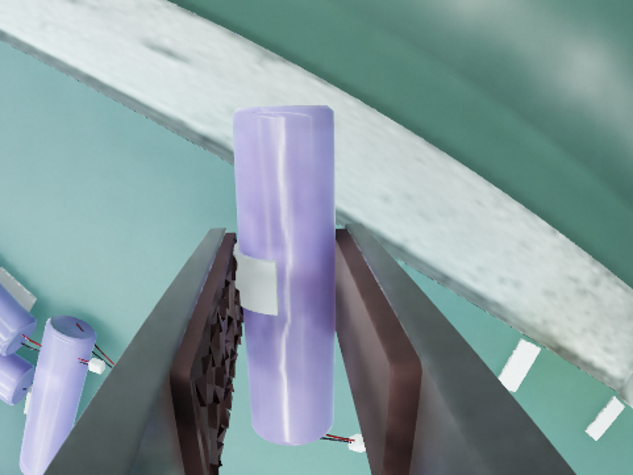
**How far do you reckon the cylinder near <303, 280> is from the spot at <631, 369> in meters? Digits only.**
0.164

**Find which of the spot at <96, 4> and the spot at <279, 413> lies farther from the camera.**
spot at <96, 4>

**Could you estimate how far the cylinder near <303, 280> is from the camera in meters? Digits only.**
0.082

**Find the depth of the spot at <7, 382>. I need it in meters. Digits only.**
0.135

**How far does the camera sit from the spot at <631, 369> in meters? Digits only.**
0.163

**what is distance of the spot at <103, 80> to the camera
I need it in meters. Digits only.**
0.141

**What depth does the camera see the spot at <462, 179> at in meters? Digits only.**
0.150

